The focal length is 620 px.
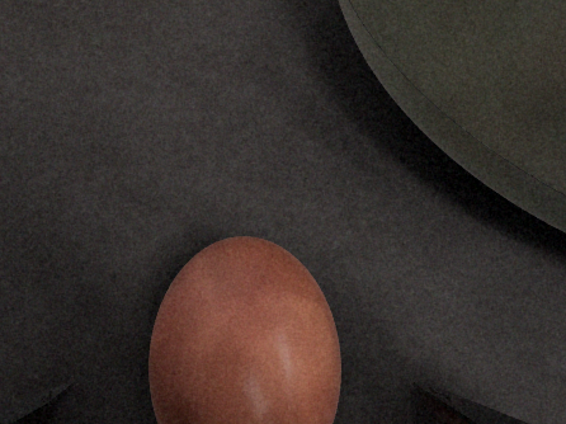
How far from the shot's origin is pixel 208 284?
0.412 ft

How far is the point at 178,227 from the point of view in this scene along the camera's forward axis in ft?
0.586

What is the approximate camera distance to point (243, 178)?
7.46 inches

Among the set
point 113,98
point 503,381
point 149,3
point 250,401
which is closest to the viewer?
point 250,401

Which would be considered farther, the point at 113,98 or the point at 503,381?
the point at 113,98

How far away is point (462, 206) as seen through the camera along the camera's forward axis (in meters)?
0.189

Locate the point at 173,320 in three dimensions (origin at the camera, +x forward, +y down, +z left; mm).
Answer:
(124, 22, 22)

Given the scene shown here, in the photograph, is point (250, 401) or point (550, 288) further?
point (550, 288)

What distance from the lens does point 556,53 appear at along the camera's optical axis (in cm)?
12.7

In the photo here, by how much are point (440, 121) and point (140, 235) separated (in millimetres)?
87

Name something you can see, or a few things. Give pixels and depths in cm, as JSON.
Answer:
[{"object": "brown egg", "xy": [273, 415], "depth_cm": 11.4}]

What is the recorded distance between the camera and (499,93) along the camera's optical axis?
0.142 metres

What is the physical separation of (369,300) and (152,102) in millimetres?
96

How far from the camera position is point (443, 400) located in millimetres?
113

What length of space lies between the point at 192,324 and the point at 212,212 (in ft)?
0.214

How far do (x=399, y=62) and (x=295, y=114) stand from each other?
0.049 meters

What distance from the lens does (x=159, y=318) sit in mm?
130

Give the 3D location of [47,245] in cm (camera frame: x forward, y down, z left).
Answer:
(17.3, 1.0, 6.7)
